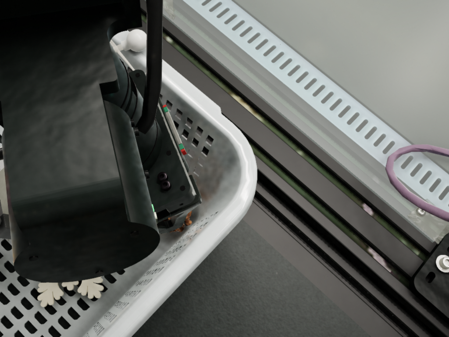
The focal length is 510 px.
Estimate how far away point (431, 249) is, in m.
0.448
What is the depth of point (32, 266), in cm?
19.5
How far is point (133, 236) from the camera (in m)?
0.199
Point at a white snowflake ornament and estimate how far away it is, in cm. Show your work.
Pixel: (48, 293)
Endpoints: (39, 294), (63, 294)
Size in pixels = 63 − 39 = 24 px
Actual size ≈ 1.9 cm
Distance from the camera = focal length × actual size ÷ size in pixels = 510 × 1.9 ÷ 24 = 40.4 cm
